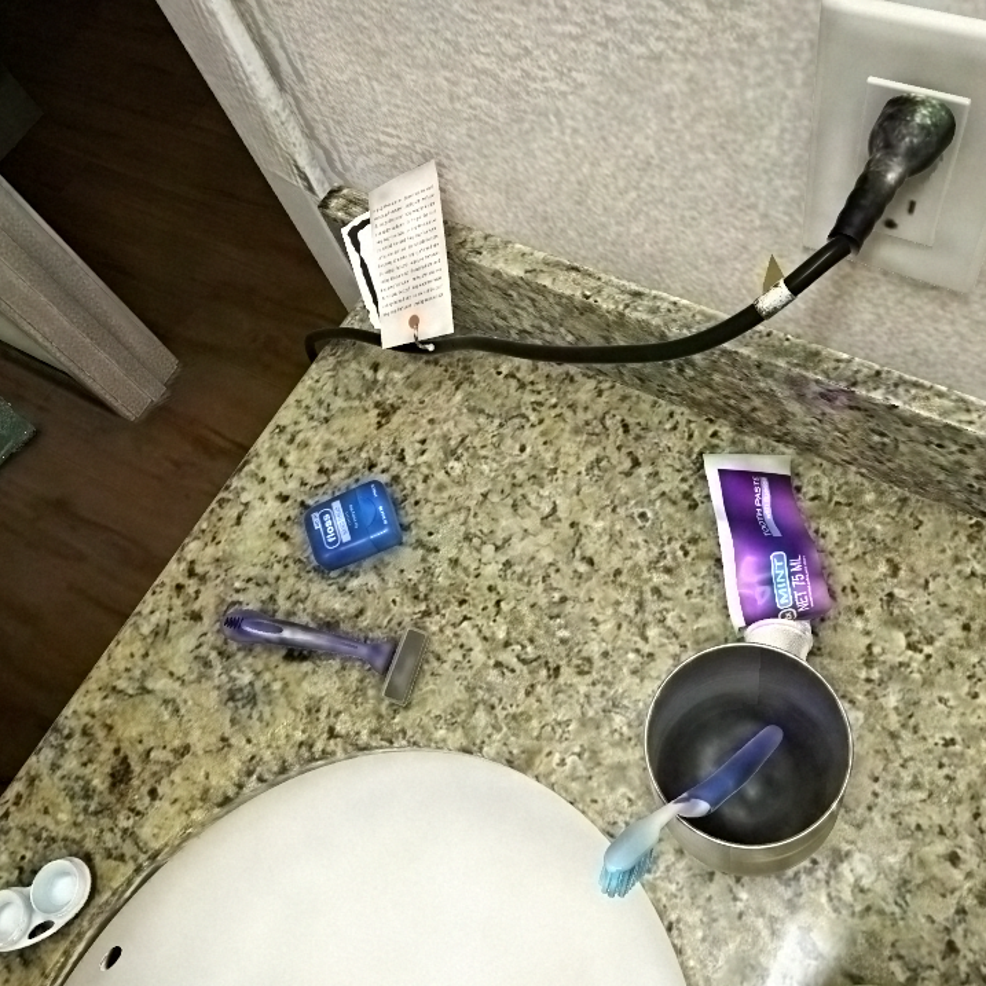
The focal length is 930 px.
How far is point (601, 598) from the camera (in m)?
0.505
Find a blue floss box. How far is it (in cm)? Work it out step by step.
Position in the image: (352, 523)
Endpoints: (309, 543), (394, 509)
Size in the image = √((394 - 309)² + (543 - 509)²) = 92 px
Actual size ≈ 5.2 cm
Distance from the camera = focal length · actual size / size in the image = 930 · 5.2 / 92 = 52.6 cm
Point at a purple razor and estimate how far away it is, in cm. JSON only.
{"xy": [271, 627], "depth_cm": 51.7}
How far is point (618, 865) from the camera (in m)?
0.280
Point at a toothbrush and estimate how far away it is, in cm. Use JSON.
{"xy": [631, 861], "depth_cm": 28.3}
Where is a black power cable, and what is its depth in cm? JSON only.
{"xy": [406, 209], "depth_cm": 49.2}
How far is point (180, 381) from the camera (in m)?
1.747
